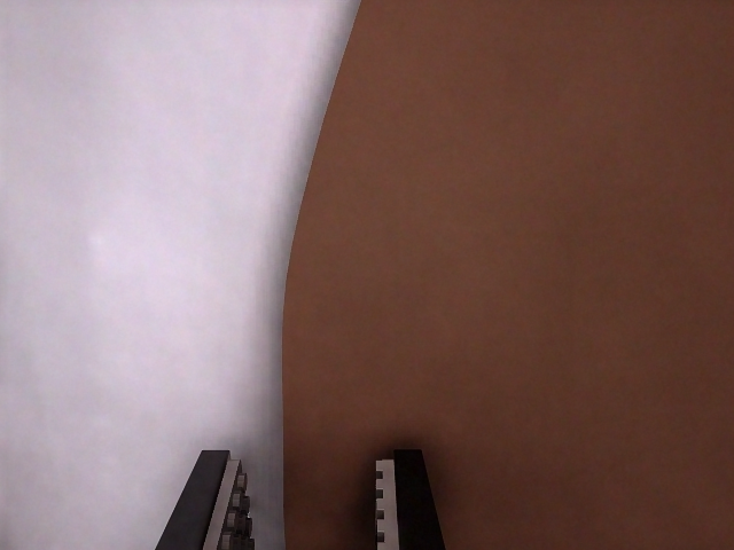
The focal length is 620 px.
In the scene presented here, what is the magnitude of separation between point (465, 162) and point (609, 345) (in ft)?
0.129

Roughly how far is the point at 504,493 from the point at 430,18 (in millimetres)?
83

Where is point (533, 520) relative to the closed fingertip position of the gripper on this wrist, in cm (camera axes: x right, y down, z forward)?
(4.1, 0.5, 1.0)

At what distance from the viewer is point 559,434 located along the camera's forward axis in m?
0.108

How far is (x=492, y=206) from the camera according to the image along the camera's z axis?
0.090m

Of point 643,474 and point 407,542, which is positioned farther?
point 643,474

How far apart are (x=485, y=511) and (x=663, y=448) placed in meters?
0.034

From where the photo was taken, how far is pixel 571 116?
0.084 m

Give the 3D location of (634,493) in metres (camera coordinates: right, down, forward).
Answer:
(0.049, 0.040, 0.113)

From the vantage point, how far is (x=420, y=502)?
94 mm

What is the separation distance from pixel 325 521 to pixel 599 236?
0.075 metres

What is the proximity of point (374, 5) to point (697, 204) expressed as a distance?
53 millimetres

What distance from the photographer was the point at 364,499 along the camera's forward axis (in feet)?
0.385

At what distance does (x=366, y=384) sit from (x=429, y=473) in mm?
23

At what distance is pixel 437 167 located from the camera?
0.287 ft

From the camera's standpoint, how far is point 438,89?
8.3 centimetres

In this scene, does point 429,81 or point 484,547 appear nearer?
point 429,81

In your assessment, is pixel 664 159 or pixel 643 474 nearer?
pixel 664 159

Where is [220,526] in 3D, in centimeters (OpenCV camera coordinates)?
(-2.2, 3.7, 9.1)

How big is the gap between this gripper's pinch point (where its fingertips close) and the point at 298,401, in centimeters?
2.0

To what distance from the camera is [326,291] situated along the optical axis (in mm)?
98

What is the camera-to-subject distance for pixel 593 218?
9.0 cm

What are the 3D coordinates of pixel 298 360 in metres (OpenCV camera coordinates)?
(-0.011, 0.014, 0.104)
